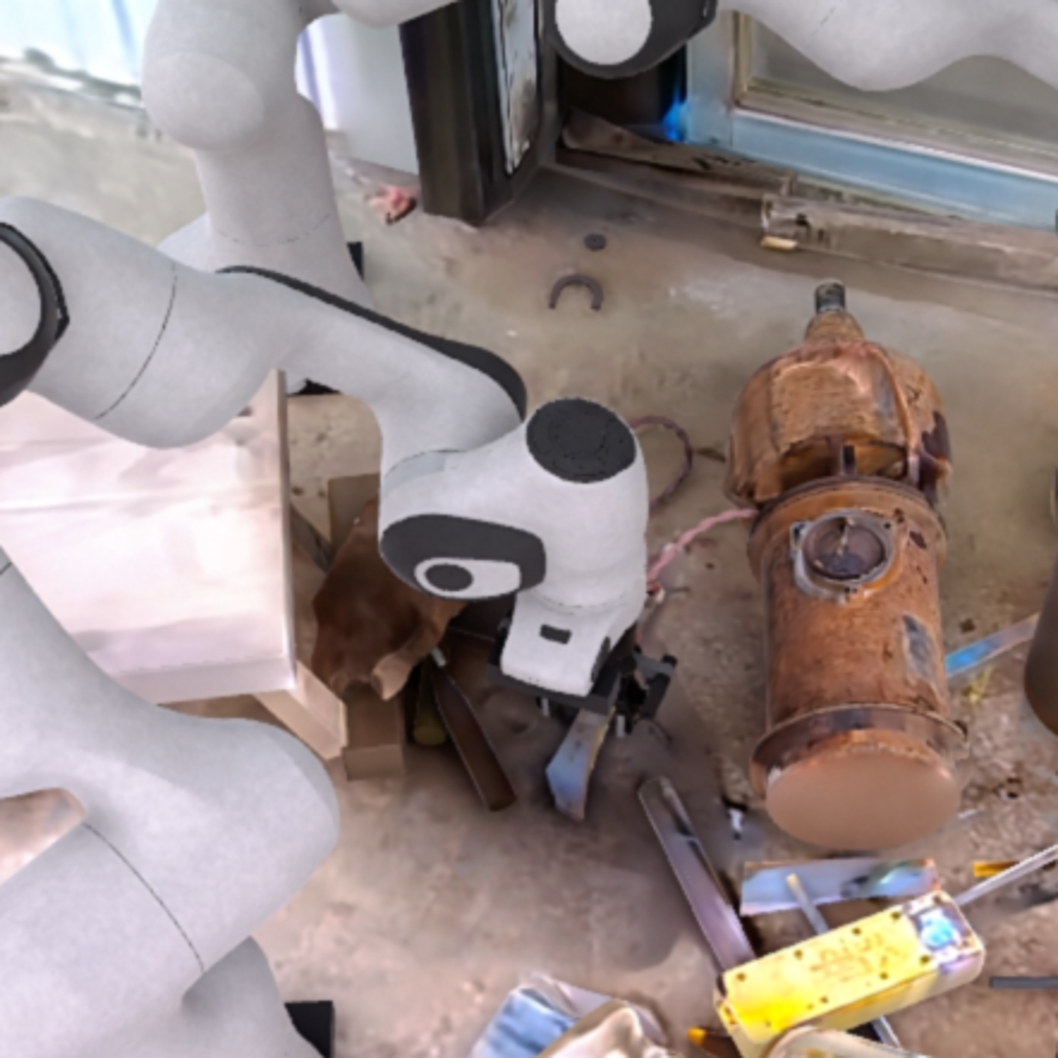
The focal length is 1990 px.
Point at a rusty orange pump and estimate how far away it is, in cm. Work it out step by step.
Location: (858, 432)
Opposite edges: (751, 571), (945, 557)
Span in pixels = sqrt((945 - 751)^2 + (571 - 557)^2) = 195 px
Real span ≈ 14.8 cm
Distance from the camera = focal length * real span / span in pixels = 1990 * 14.8 / 195 = 151.0 cm
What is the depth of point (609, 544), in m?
1.295
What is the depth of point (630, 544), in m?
1.311
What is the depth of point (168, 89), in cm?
145.5
